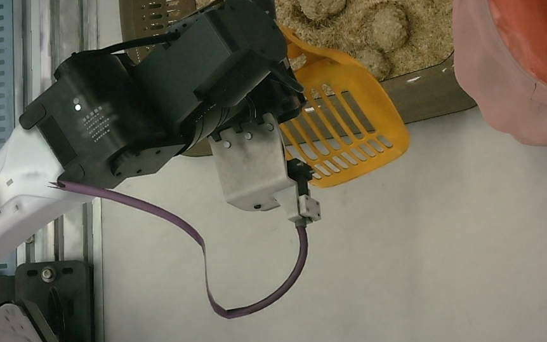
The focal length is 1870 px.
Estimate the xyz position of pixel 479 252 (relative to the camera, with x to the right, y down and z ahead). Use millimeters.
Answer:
(185, 73, 1679)

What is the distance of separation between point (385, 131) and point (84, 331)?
410 mm

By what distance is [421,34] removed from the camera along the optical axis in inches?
67.01

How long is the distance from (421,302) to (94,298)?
0.317m

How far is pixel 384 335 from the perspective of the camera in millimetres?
1693

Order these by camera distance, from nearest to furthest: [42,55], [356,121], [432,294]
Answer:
[356,121]
[432,294]
[42,55]

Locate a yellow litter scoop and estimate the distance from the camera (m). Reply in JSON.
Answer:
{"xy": [379, 114], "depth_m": 1.493}

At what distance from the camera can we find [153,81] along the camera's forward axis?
128.7 cm

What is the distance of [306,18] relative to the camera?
1.742 meters

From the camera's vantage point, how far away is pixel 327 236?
1719 mm

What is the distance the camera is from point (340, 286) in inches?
67.32

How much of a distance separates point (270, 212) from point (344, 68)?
0.284 m

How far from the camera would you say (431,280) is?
5.537 ft

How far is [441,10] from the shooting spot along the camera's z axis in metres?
1.699

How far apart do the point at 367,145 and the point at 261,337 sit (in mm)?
289

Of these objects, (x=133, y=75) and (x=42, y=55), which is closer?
(x=133, y=75)

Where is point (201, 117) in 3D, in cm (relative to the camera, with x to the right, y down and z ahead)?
(-5.1, -3.8, 131.1)

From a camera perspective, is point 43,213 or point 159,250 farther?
point 159,250
